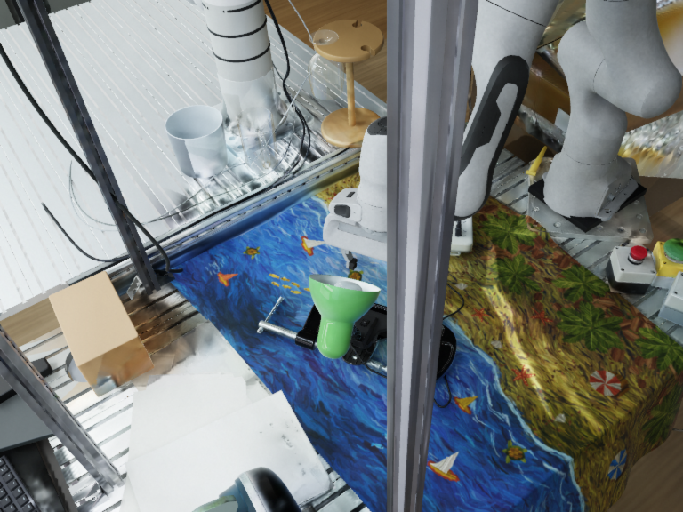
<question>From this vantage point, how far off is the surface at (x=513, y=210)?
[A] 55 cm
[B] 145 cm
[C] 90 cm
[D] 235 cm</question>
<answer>B</answer>
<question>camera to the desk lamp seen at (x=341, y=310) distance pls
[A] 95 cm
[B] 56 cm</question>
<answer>A</answer>
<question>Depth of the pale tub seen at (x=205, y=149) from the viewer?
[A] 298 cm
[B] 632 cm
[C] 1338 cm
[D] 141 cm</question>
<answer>D</answer>
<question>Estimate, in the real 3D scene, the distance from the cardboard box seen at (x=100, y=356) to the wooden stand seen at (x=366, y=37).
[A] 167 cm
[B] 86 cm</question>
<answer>B</answer>
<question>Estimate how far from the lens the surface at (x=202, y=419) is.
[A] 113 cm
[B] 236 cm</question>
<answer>A</answer>
